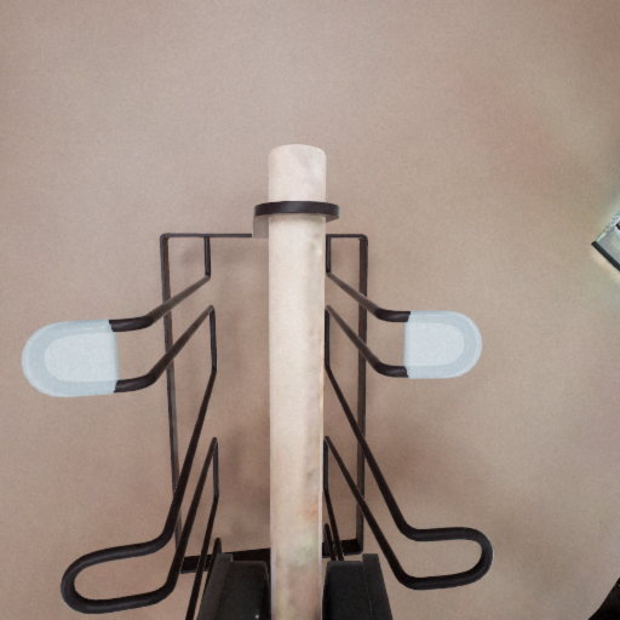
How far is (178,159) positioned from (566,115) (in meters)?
0.296

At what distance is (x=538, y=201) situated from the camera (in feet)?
1.025

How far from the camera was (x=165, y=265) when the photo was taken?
0.241 m

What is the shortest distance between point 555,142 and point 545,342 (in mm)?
160

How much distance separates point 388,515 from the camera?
32.9 cm

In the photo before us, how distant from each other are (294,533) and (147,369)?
0.225 meters

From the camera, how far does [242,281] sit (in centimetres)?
28.7

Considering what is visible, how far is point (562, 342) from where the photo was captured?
0.333m

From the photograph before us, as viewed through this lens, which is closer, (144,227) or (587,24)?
(144,227)

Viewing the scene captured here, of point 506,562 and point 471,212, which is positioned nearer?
point 471,212

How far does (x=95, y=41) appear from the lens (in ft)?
0.834

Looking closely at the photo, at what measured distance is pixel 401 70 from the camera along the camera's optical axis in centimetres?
28.4

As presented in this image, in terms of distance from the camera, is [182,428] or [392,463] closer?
[182,428]

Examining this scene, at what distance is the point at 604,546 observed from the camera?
1.206 ft

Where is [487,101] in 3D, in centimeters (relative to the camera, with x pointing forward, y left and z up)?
(29.6, -13.4, 15.8)

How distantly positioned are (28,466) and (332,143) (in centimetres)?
32.1

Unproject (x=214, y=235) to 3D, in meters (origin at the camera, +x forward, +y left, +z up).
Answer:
(0.240, 0.058, 0.046)
